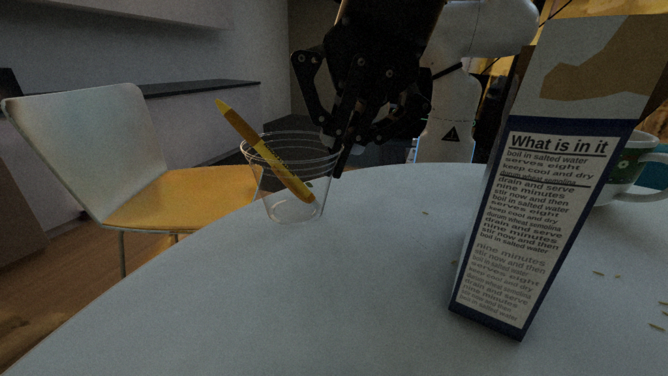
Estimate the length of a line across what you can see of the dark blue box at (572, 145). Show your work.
Physical size ≈ 15.8 cm
Endpoints: (514, 340), (611, 15)
Size in pixels = √((611 - 514)² + (340 - 15)²) = 339 px
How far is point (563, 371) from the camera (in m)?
0.138
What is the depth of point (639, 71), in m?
0.090
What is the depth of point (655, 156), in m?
0.245
